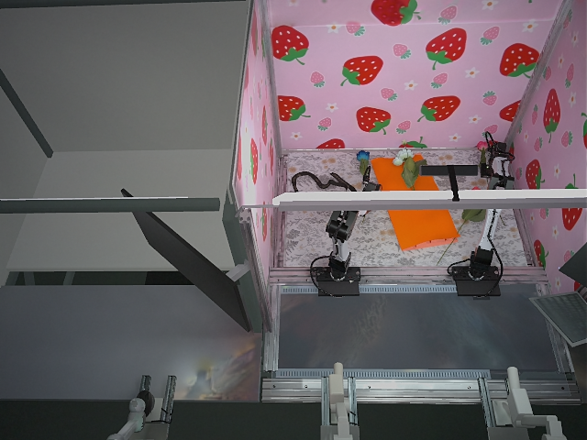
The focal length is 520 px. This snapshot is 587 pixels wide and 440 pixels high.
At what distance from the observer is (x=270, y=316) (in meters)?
2.131

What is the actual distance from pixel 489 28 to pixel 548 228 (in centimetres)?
89.7

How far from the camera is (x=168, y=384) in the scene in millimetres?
2078

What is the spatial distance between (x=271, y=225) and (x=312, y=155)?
483 millimetres

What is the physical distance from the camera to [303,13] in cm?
215.4

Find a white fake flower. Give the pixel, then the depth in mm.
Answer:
[409,166], 2623 mm

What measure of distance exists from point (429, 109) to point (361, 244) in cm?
76.4

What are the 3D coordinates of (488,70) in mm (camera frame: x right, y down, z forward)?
(890, -685, 2367)

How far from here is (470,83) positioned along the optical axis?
2.436 meters

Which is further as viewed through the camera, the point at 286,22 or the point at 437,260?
the point at 437,260

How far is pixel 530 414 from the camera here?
1.723 metres

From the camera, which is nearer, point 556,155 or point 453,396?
point 453,396

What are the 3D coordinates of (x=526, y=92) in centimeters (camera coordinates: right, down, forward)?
(109.7, -60.4, 244.4)

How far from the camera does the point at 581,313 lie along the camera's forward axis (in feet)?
5.832

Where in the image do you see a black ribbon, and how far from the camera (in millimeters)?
(322,185), 2640 millimeters

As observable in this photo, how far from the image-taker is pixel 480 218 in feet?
8.142

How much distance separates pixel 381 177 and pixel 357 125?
0.978 feet

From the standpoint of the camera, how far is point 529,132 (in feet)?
8.105

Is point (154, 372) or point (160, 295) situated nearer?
point (154, 372)
